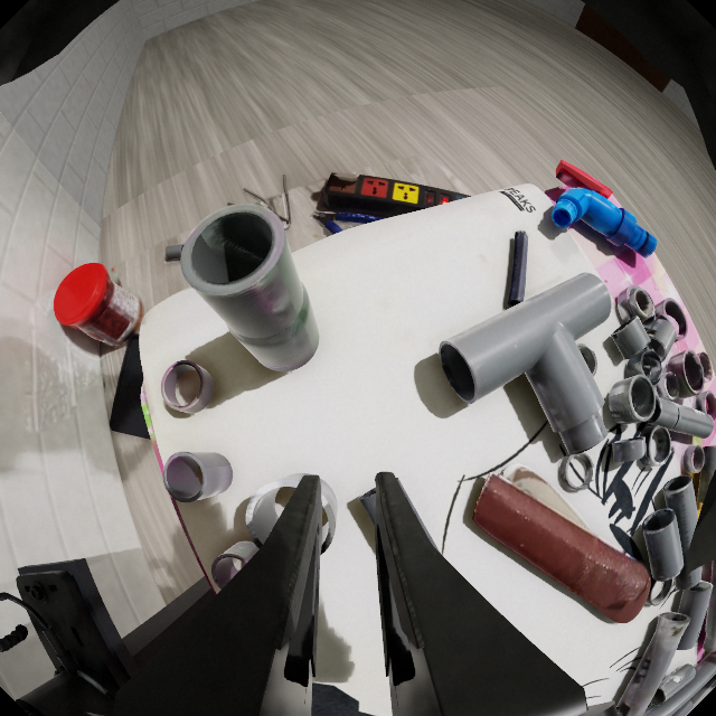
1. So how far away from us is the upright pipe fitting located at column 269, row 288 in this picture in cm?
9.9 centimeters
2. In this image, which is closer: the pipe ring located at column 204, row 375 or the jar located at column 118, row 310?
the pipe ring
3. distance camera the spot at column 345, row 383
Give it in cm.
17.4 centimeters
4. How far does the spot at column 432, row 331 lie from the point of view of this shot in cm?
18.3 centimeters
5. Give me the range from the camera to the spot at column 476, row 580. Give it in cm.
14.5 centimeters
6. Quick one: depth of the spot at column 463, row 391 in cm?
16.8 centimeters
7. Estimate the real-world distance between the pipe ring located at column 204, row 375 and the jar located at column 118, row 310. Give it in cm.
39.5 centimeters
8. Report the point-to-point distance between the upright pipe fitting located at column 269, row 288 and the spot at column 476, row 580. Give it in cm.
17.4 centimeters
